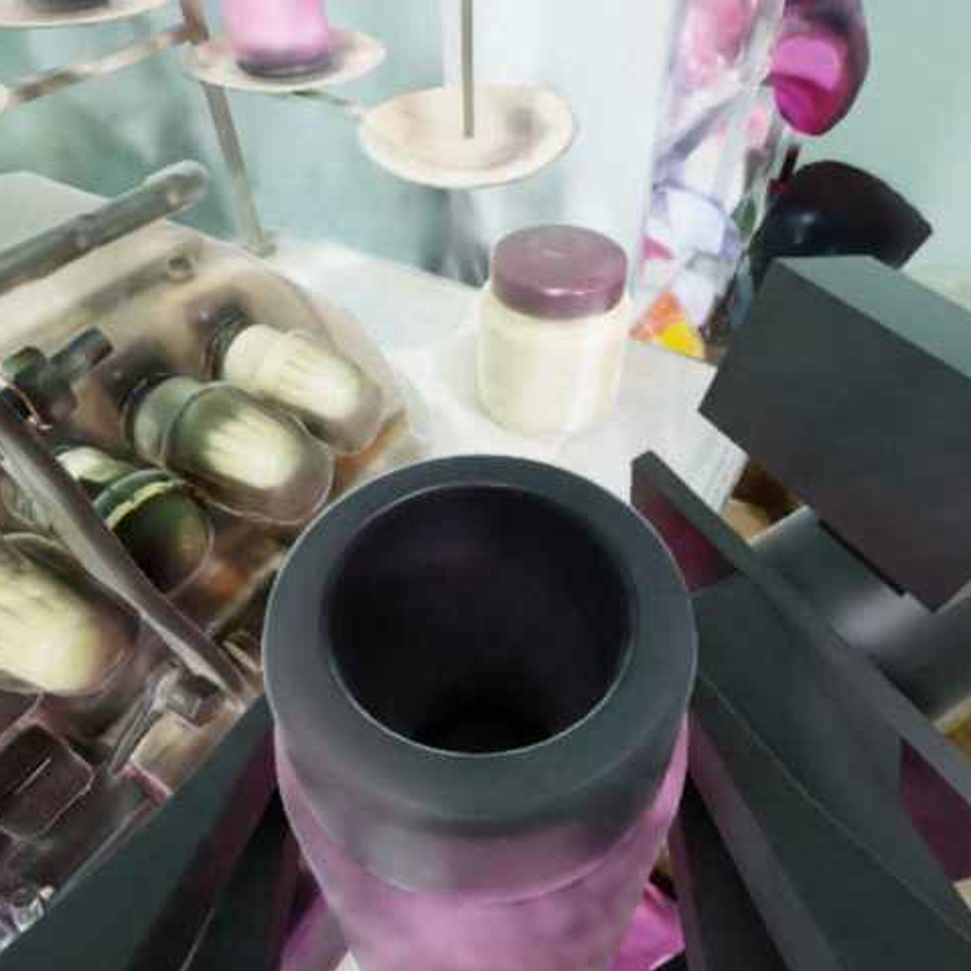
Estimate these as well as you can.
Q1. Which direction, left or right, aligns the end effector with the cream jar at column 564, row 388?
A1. right

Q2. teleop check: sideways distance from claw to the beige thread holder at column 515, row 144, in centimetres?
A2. right: 1.6

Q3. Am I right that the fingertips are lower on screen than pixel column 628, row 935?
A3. no

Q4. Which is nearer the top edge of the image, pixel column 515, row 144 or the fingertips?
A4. pixel column 515, row 144

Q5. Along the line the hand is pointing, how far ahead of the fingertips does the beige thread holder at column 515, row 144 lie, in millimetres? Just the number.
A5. 356

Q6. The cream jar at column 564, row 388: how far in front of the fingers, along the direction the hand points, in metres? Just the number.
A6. 0.287

